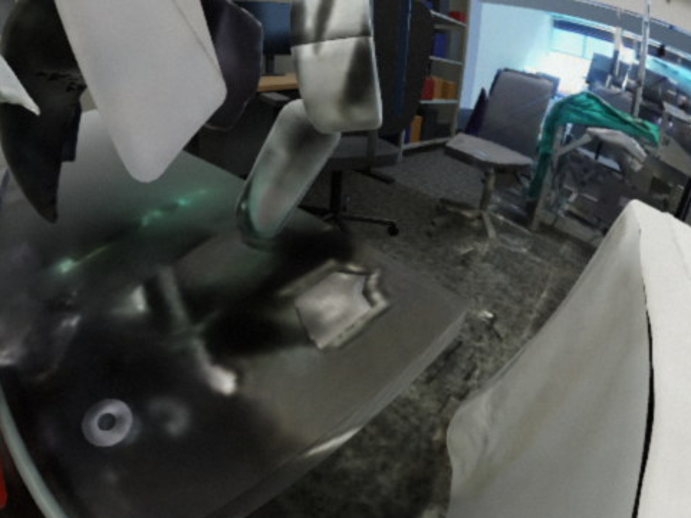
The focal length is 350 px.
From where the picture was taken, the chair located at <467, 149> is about 156.0 centimetres away.
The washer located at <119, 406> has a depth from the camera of 10.1 centimetres.
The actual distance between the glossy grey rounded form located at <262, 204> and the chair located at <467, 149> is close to 160.2 centimetres.
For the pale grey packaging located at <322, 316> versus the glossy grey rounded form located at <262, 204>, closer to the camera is the pale grey packaging.
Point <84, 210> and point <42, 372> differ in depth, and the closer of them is point <42, 372>.
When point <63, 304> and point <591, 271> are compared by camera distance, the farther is point <591, 271>.
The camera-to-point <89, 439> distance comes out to 8.6 centimetres.
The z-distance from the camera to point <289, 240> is 21.2 centimetres.
